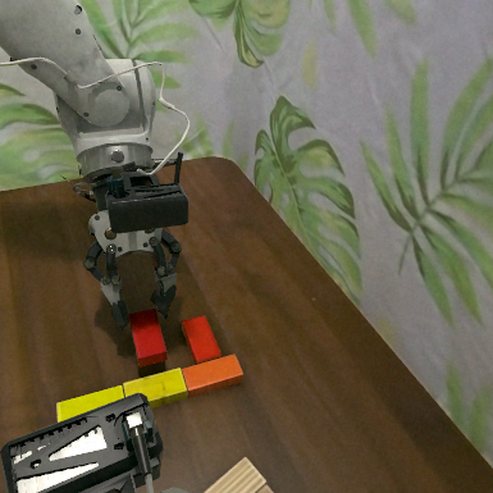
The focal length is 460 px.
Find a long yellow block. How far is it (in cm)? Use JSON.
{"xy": [176, 388], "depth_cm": 46.4}
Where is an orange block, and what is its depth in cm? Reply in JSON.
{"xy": [224, 368], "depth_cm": 48.8}
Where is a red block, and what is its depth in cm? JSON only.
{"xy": [150, 336], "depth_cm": 47.1}
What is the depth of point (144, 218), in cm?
39.4
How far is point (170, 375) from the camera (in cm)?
47.5
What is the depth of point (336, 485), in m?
0.420
